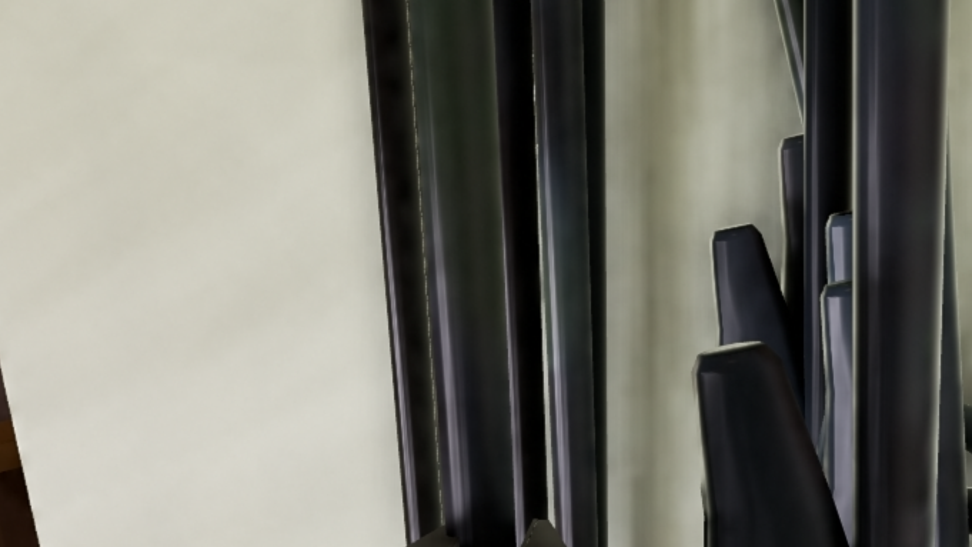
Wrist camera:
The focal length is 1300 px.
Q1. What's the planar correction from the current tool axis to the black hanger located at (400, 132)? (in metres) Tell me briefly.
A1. Move the gripper 0.024m to the left and 0.035m up.

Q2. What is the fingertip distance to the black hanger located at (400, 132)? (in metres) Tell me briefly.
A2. Distance is 0.092m.

